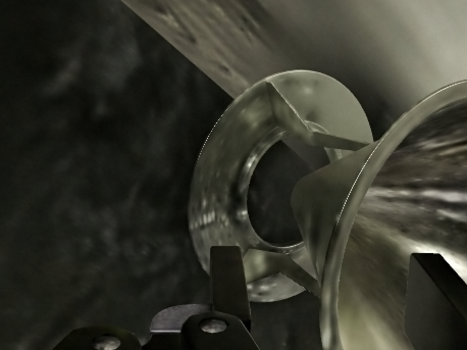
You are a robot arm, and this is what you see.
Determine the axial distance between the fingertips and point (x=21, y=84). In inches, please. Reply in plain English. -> In the gripper's forward direction, the gap from the tips to point (x=21, y=84) measures 2.0in.
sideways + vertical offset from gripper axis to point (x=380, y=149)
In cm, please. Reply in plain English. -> The sideways and vertical offset from the gripper's axis to point (x=380, y=149) is 1.8cm right and 2.8cm up.
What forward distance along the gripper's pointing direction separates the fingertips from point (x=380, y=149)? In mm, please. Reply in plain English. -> Along where the gripper points, the separation between its tips and point (x=380, y=149) is 22mm.
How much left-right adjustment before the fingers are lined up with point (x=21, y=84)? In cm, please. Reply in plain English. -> Seen from the wrist camera, point (x=21, y=84) is offset from the fingertips by 8.7cm left.
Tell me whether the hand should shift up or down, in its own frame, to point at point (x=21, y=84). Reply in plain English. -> To aim directly at point (x=21, y=84), the end effector must shift, in its own frame, up.
